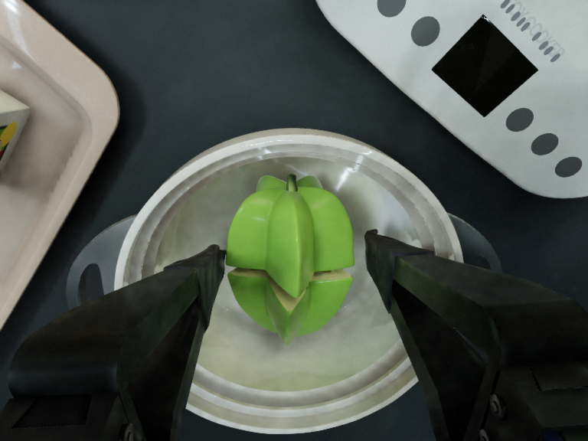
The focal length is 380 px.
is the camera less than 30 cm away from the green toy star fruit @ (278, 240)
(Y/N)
Y.

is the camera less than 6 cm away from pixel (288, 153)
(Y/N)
N.

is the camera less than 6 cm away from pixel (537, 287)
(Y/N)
N.

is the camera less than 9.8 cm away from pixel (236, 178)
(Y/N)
N.

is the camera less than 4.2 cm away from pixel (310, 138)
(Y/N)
N.

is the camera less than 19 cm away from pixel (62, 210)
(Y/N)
Y.

